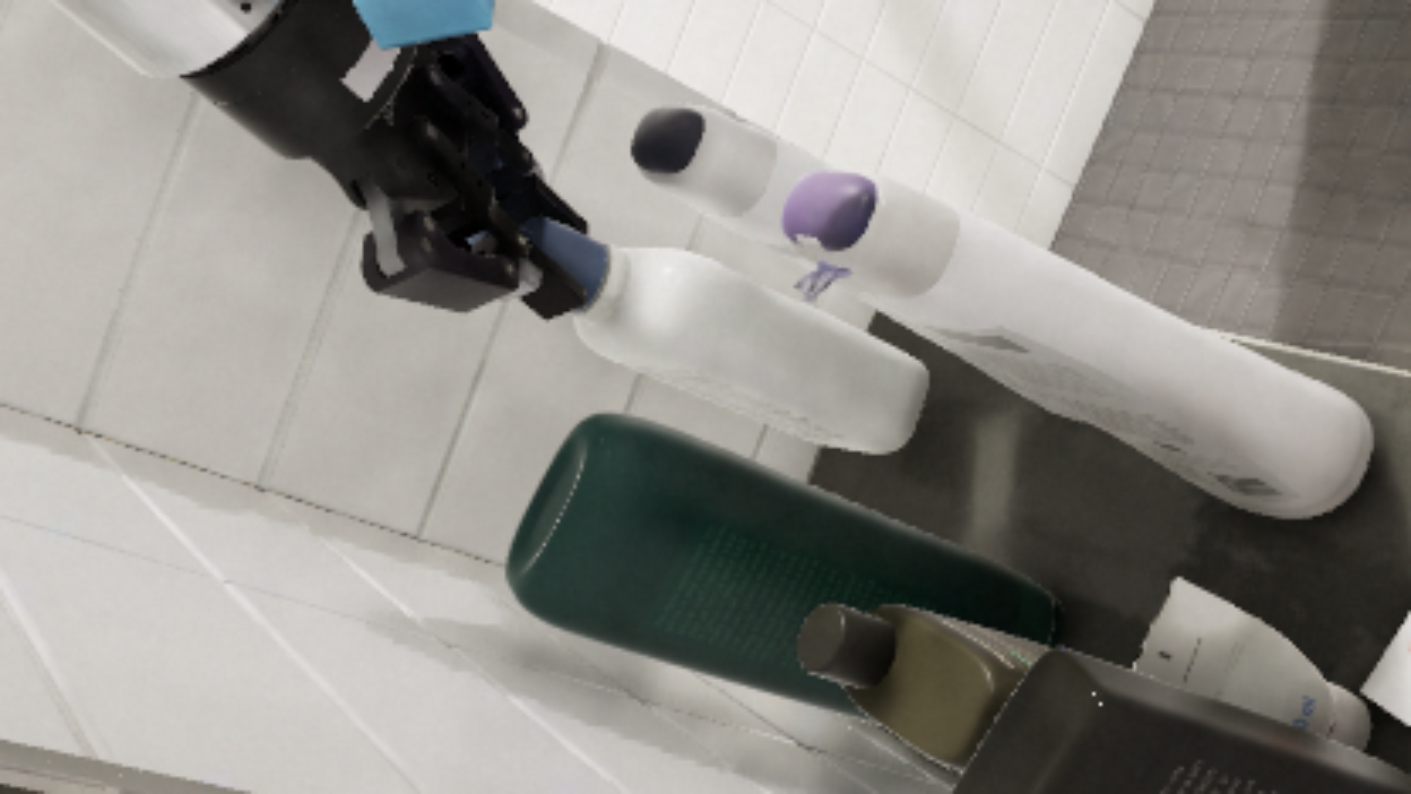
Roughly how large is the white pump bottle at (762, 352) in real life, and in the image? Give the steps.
Real span ≈ 14.3 cm
Endpoints: (624, 293), (919, 420)
Span in the image = √((919 - 624)² + (420 - 293)²) = 321 px
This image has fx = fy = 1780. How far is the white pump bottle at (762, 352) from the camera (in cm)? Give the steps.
Depth = focal length × real span / span in the image = 1780 × 14.3 / 321 = 79.3 cm
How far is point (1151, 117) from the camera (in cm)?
223.2
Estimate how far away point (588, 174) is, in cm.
79.9
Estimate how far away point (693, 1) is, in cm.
194.9
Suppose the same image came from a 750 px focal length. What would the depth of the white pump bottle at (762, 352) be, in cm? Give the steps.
Depth = focal length × real span / span in the image = 750 × 14.3 / 321 = 33.4 cm
